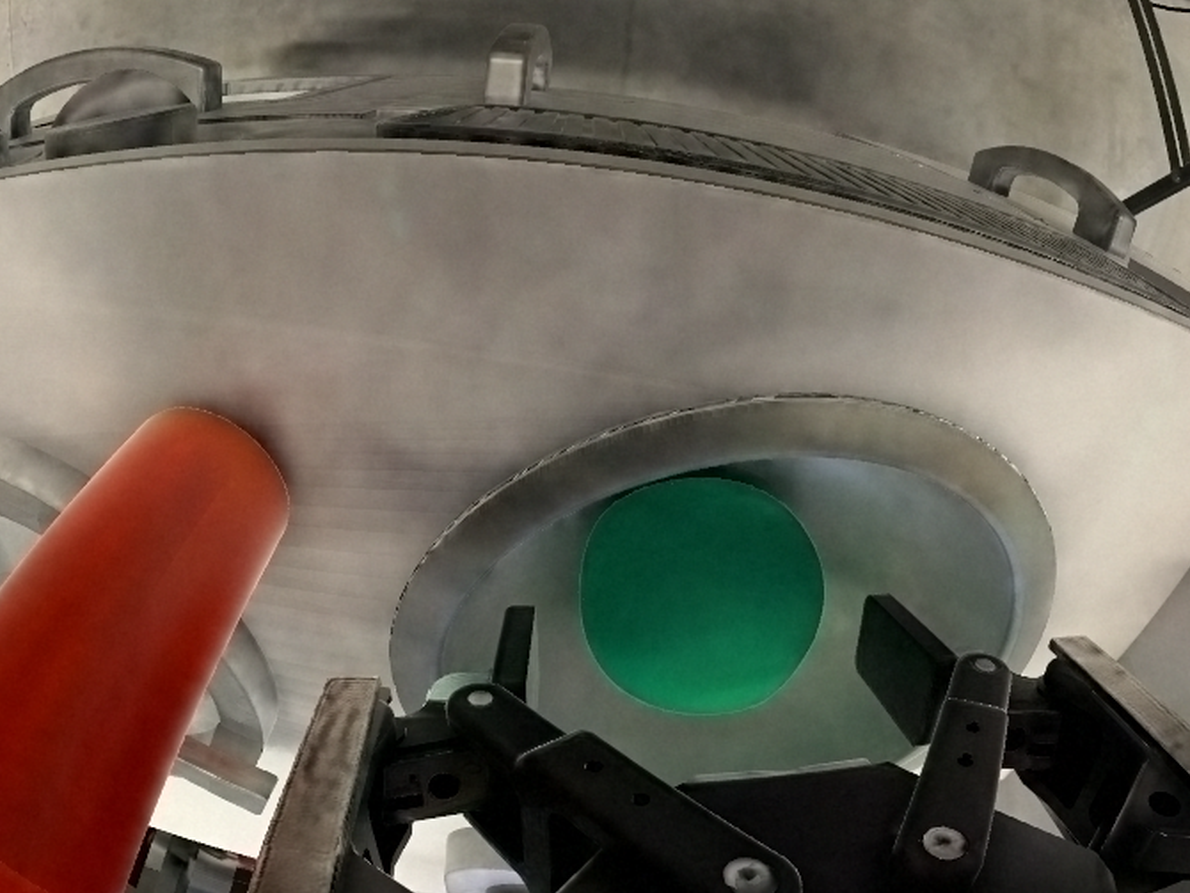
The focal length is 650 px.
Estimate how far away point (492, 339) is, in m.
0.096
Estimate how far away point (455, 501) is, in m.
0.115
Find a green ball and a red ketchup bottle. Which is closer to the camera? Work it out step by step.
Green ball: pixel (690, 620), depth ≈ 14.3 cm
Red ketchup bottle: pixel (32, 687), depth ≈ 5.3 cm
Depths: 5.3 < 14.3
Closer to the camera: red ketchup bottle
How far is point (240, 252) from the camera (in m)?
0.088
